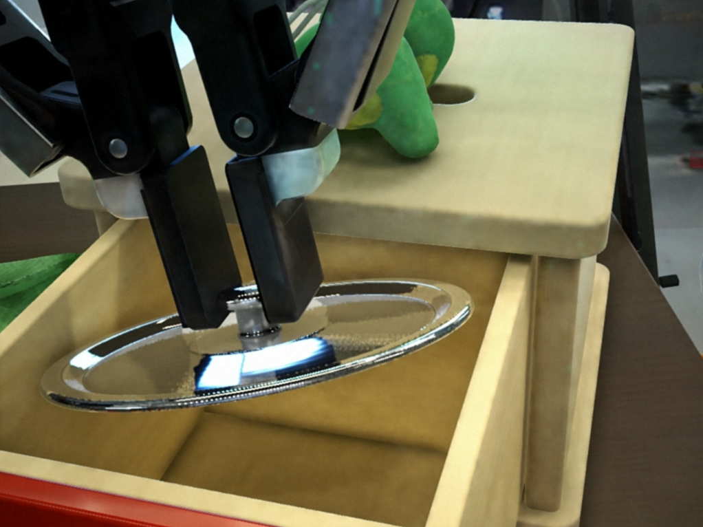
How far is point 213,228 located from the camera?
0.707 feet

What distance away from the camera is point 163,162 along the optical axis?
200 millimetres

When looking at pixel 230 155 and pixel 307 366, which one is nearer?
pixel 307 366

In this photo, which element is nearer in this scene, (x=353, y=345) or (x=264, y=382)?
(x=264, y=382)

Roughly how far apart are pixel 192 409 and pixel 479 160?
12.7cm

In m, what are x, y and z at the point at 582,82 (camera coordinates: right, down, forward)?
(0.071, -0.056, 0.292)

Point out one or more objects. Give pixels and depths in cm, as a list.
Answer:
- silver pot lid (160,347): 22.3 cm

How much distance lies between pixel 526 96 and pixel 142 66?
0.124 m

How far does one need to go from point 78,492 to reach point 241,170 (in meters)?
0.069

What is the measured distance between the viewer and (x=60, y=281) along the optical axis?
233mm

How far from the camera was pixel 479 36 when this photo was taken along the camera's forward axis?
334mm

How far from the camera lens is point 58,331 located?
0.228 meters

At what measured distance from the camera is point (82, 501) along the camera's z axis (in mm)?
168

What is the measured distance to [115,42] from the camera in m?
0.184

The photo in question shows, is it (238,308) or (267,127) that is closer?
(267,127)

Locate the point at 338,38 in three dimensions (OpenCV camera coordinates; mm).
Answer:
(-2, -40, 170)

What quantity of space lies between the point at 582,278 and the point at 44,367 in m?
0.142

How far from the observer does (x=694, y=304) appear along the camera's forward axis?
158.8cm
